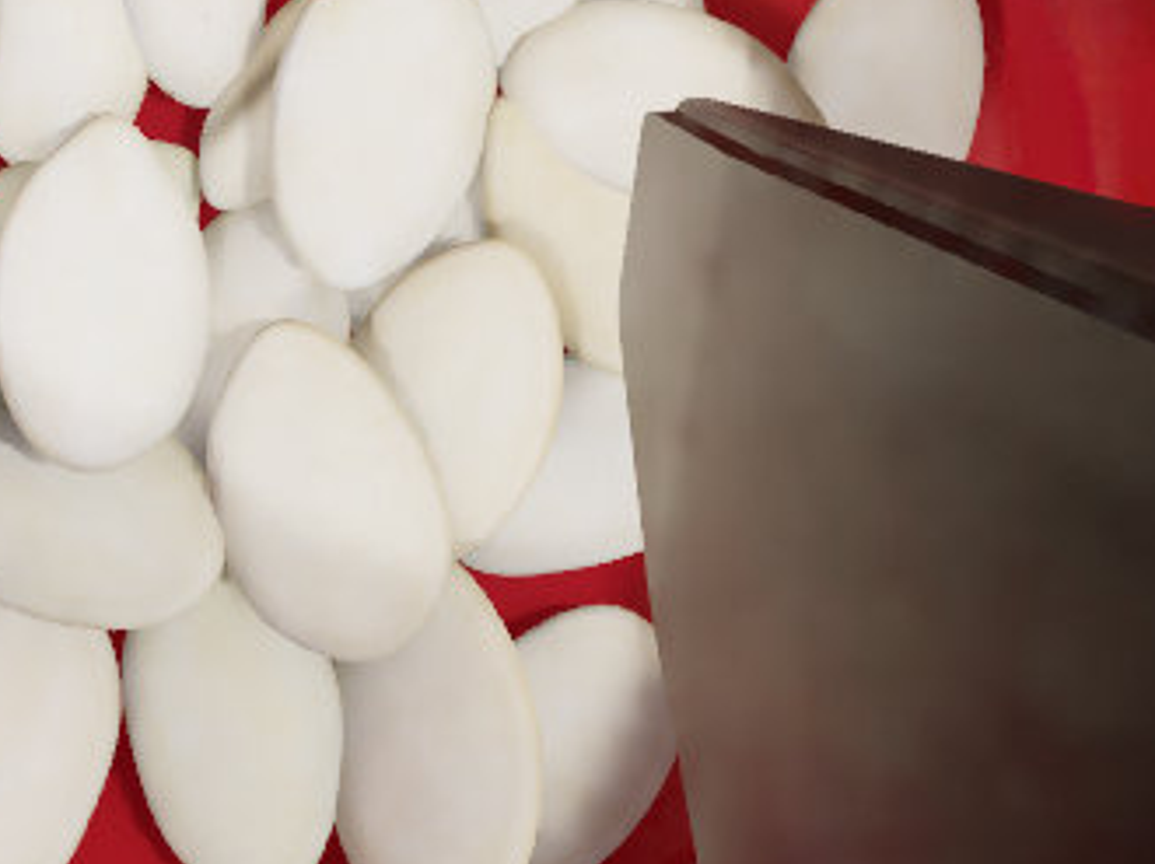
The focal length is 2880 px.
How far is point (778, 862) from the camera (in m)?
0.082
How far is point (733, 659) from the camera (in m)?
0.088
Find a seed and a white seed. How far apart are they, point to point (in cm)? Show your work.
Seed: at (92, 344), depth ≈ 15.6 cm
White seed: at (327, 484), depth ≈ 15.5 cm
Gap across the image ≈ 1.5 cm
Depth gap = 15.6 - 15.5 = 0.1 cm
Distance = √(gap across the image² + depth gap²) = √(1.5² + 0.1²) = 1.5 cm
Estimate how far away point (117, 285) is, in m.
0.156
